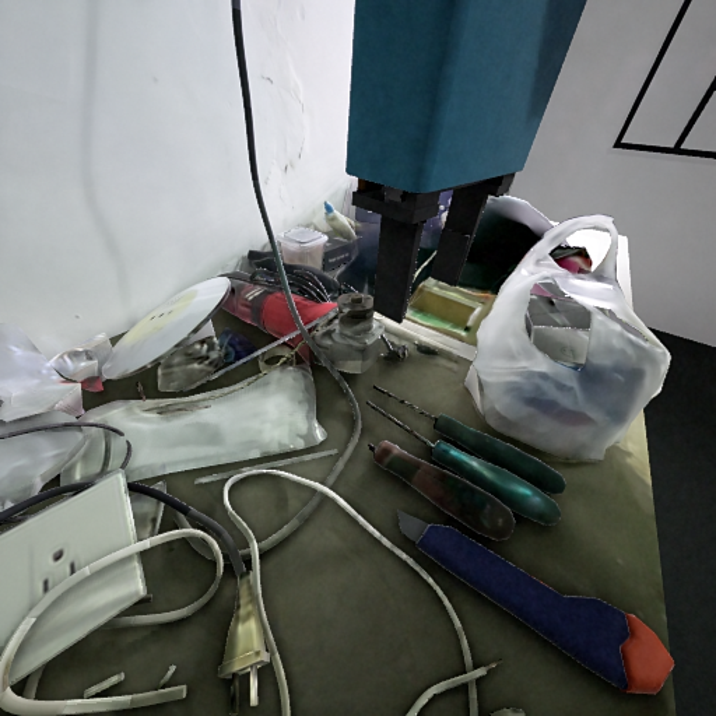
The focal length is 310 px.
further back: the blue utility knife at (597, 620) or the white plastic bag at (582, 385):
the white plastic bag
camera proximity the surface at (428, 470) vs the surface at (255, 646):
the surface at (255, 646)
the surface at (98, 609)–the surface at (428, 470) distance:
235 mm
farthest of the surface at (98, 609) and the surface at (697, 557):
the surface at (697, 557)
